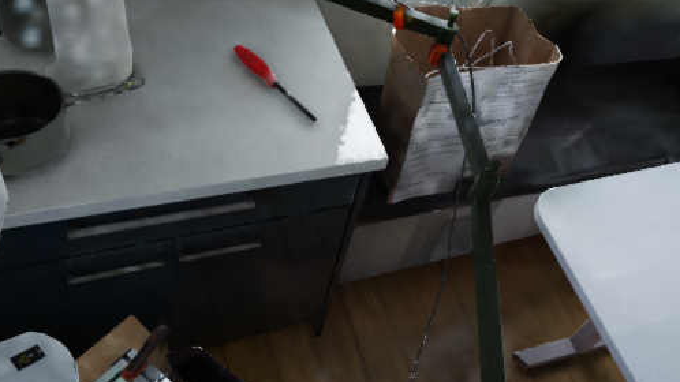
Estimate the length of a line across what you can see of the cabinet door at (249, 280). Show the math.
Physical size ≈ 40.0 cm
Edges: (173, 295), (334, 265)
Size in pixels = √((334 − 173)² + (295 − 265)²) = 164 px
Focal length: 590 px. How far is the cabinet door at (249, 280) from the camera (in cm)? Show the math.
Depth = focal length × physical size ÷ size in pixels = 590 × 40.0 ÷ 164 = 143.9 cm
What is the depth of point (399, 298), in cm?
207.4
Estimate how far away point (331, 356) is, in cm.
187.3
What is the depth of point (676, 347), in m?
1.336
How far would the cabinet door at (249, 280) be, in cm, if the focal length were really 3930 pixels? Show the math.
Depth = focal length × physical size ÷ size in pixels = 3930 × 40.0 ÷ 164 = 958.5 cm
